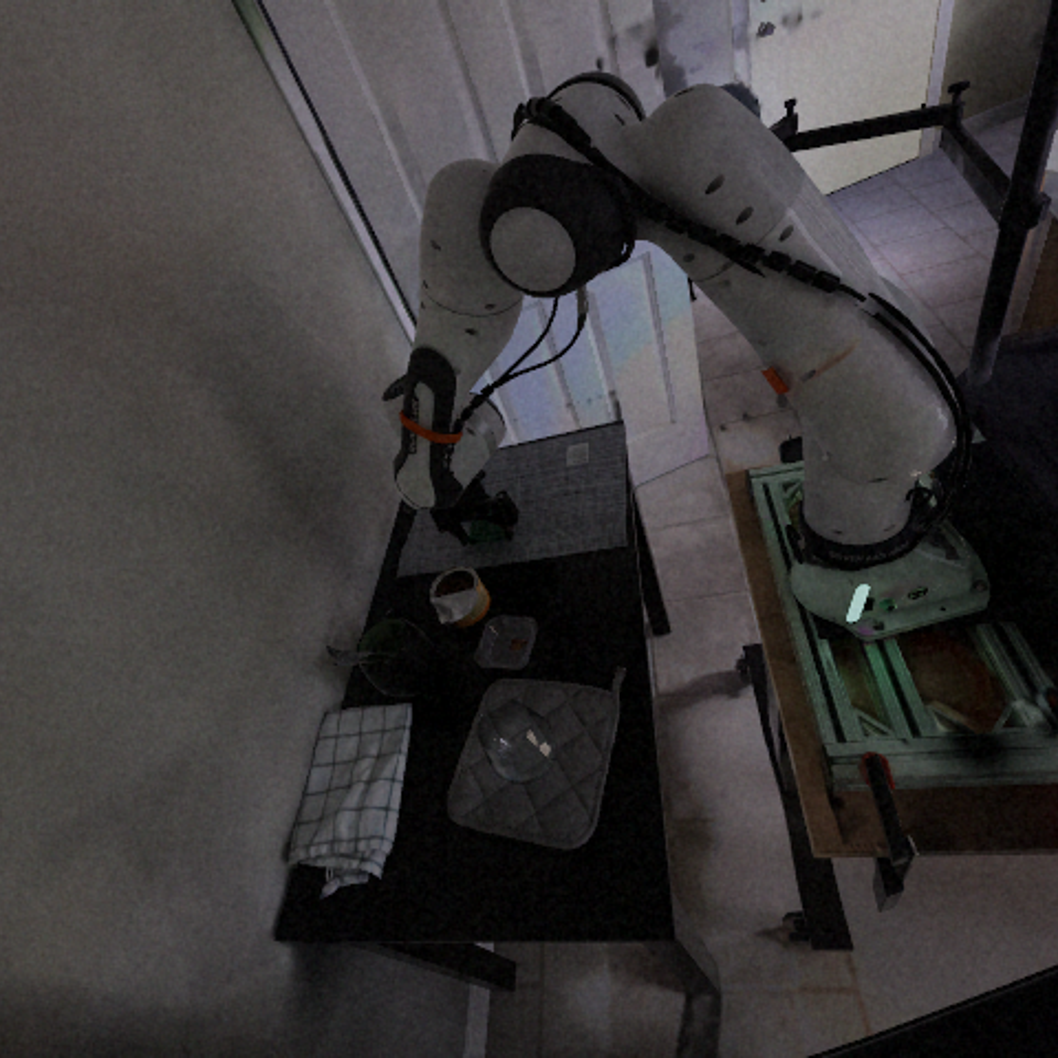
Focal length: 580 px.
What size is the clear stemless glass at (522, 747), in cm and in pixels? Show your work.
True span ≈ 10.6 cm
Opposite edges: (484, 709), (546, 771)
Span in the image = √((546 - 484)² + (771 - 709)²) = 88 px
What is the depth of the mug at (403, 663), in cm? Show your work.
True span ≈ 12.8 cm
Opposite edges: (368, 628), (427, 687)
Span in the image = √((427 - 368)² + (687 - 628)²) = 83 px
Depth = focal length × true span / span in the image = 580 × 12.8 / 83 = 89.4 cm
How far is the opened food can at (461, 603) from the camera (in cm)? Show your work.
True span ≈ 10.6 cm
Opposite edges: (445, 571), (473, 625)
Span in the image = √((473 - 445)² + (625 - 571)²) = 61 px
Depth = focal length × true span / span in the image = 580 × 10.6 / 61 = 100.8 cm
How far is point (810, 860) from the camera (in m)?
1.13
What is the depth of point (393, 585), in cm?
109.4
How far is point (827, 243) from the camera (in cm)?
44.4
